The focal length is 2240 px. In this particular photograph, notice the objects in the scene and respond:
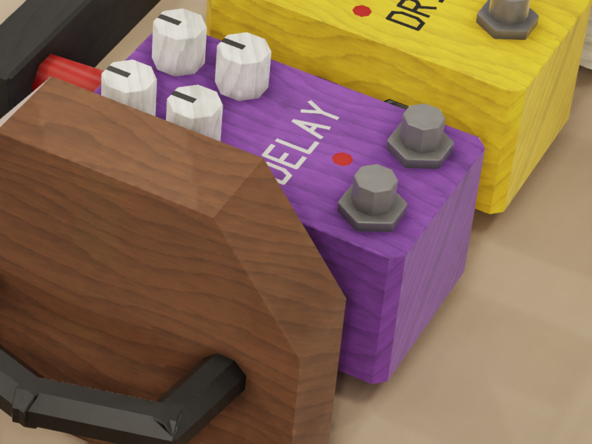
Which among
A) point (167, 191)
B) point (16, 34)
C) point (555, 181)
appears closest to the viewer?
point (167, 191)

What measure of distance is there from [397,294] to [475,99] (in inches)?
2.95

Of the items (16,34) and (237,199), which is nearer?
(237,199)

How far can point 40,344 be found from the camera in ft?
1.785

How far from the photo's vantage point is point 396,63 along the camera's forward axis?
1.981 ft

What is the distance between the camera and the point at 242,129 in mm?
570

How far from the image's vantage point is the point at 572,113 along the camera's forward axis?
671 mm

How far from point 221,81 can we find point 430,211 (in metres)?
0.068

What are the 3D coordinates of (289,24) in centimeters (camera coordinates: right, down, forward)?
(-0.2, -5.4, 61.4)

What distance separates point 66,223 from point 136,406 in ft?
0.151

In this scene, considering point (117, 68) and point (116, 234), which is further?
point (117, 68)

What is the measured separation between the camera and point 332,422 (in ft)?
1.871

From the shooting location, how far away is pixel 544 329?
60.1 cm

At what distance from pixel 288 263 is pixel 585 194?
0.163 metres

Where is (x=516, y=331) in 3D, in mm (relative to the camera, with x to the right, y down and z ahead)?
(59, 29, 600)

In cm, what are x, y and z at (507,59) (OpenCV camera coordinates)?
(5.7, -4.4, 60.1)

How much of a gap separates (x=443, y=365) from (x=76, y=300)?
0.363 feet

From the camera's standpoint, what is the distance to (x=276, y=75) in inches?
23.15

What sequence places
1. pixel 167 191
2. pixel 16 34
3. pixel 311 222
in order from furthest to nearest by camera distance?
pixel 16 34 → pixel 311 222 → pixel 167 191

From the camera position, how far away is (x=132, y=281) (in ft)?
1.688

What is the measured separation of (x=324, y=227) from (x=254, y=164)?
46mm

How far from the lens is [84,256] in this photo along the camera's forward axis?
51.7 centimetres

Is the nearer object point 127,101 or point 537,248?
point 127,101
